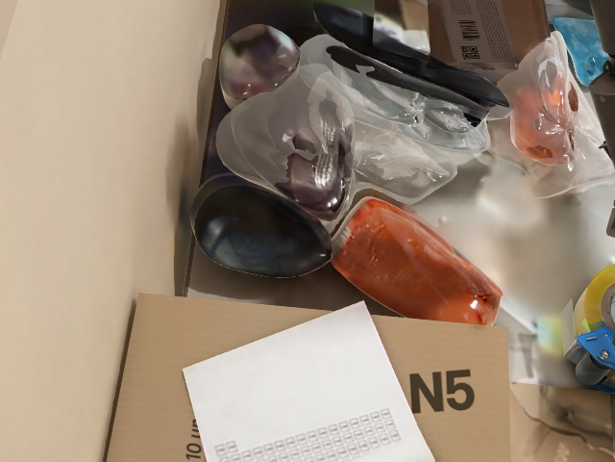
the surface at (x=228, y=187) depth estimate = 0.965 m
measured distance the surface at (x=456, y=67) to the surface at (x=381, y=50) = 0.100 m
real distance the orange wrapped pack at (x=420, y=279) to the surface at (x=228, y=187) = 0.258 m
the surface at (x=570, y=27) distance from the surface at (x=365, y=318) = 0.579 m
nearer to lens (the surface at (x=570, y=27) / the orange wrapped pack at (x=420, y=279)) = the orange wrapped pack at (x=420, y=279)
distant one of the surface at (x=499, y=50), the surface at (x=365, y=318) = the surface at (x=499, y=50)
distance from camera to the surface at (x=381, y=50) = 1.035 m
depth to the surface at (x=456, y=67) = 1.013 m
